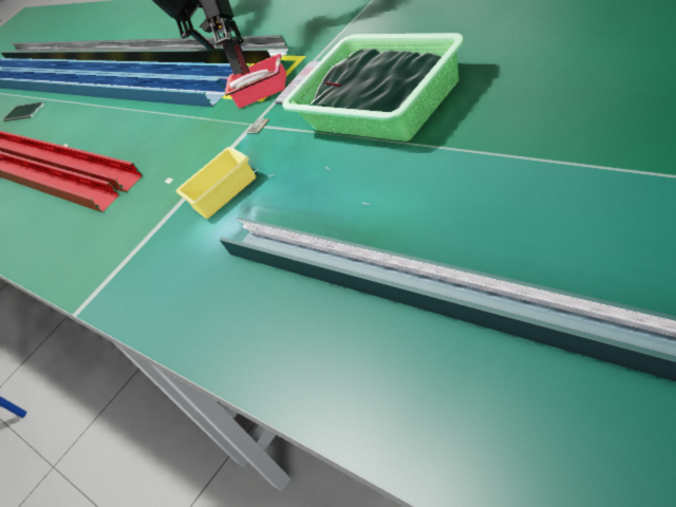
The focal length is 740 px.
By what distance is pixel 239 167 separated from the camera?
5.060 ft

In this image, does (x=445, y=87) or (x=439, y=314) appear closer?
(x=439, y=314)

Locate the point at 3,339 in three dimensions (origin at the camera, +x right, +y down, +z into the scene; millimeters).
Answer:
(-1370, 353, 3052)

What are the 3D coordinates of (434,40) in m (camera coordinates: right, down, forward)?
(0.194, -0.426, 1.491)

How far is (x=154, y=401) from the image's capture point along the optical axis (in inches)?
93.89

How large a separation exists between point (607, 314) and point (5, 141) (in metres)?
2.107

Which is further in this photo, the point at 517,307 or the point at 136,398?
the point at 136,398

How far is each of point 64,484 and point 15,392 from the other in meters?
0.608

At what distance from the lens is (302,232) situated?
51.41 inches

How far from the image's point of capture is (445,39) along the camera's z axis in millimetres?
1472

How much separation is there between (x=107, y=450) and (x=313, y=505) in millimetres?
807

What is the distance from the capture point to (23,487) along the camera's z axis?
2377 mm

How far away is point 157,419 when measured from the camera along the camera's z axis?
232.1cm

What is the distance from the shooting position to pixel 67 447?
95.23 inches

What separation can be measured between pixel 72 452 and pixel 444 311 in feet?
5.724

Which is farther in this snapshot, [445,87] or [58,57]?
[58,57]

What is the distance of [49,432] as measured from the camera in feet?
8.239
